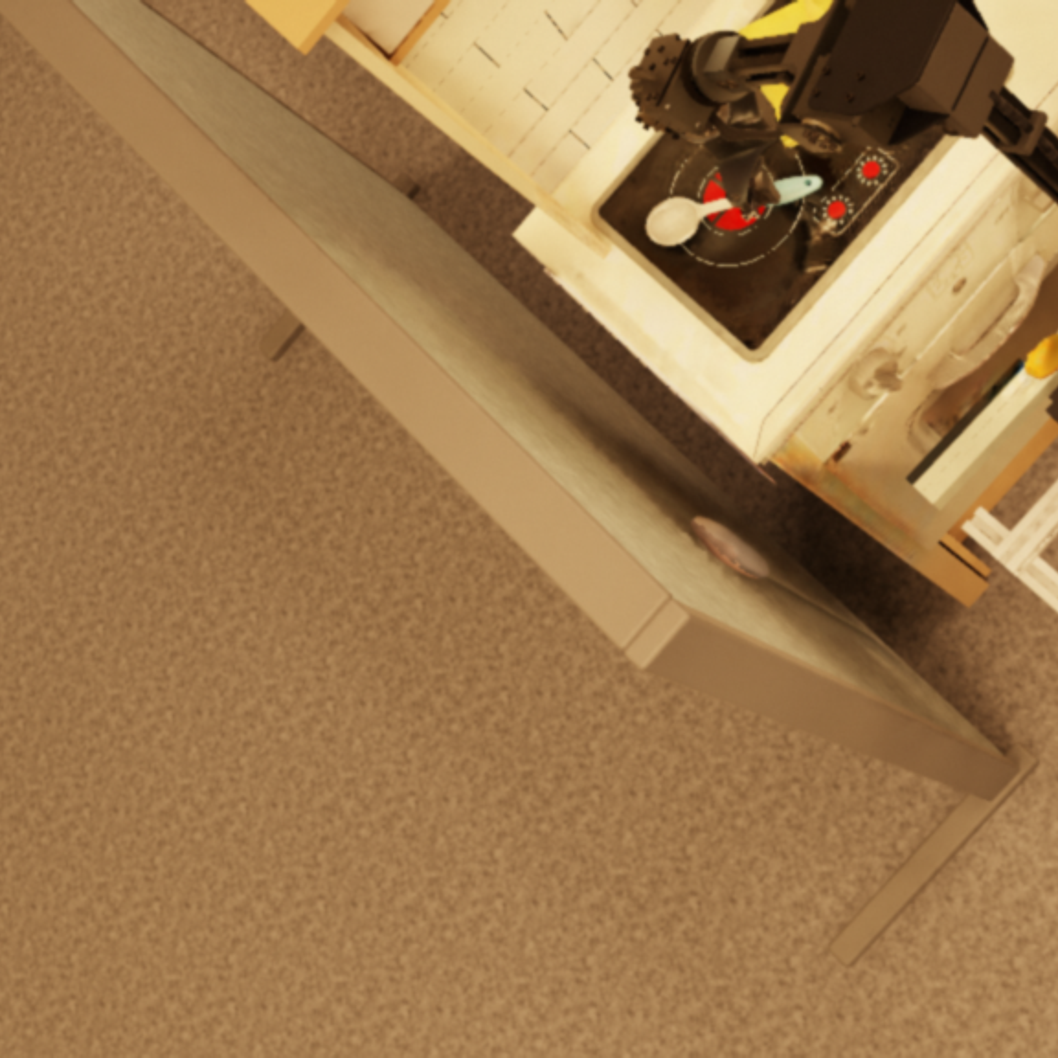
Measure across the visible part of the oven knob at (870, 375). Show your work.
Actual span ≈ 3.9 cm
Opposite edges: (848, 385), (897, 365)
Apparent span = √((897 - 848)² + (385 - 365)²) = 53 px
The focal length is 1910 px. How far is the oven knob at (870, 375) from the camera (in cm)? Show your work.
Distance = focal length · actual span / apparent span = 1910 · 3.9 / 53 = 140.5 cm
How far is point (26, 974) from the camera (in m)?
2.303
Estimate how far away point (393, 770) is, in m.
2.158
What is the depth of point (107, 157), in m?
2.536
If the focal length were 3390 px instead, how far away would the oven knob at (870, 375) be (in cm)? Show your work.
Distance = focal length · actual span / apparent span = 3390 · 3.9 / 53 = 249.5 cm
